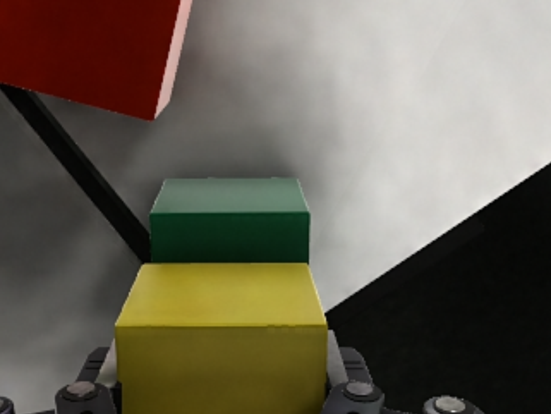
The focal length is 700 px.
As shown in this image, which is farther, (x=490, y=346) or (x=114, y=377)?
(x=490, y=346)

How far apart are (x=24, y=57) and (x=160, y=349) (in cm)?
9.6

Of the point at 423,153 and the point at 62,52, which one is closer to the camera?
the point at 62,52

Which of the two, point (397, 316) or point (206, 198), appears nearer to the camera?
point (206, 198)

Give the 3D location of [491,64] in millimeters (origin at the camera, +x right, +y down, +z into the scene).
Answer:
(77, -50, 257)

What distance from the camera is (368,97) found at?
0.846ft

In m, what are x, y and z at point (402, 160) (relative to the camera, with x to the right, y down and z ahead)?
(0.047, -0.017, 0.264)

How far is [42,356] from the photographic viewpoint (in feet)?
0.911

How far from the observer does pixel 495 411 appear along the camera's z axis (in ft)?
3.716

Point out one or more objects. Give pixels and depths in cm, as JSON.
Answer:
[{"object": "red cube", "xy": [108, 57], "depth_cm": 20.1}]

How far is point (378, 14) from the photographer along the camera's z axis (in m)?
0.251

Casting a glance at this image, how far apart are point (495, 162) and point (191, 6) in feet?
0.407

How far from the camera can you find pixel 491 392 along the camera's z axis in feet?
3.686

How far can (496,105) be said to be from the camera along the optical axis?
0.261 metres

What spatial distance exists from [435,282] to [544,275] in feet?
0.541

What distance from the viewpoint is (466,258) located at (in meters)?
1.063

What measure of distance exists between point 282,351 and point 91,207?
0.420 ft

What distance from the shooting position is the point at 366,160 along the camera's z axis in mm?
264
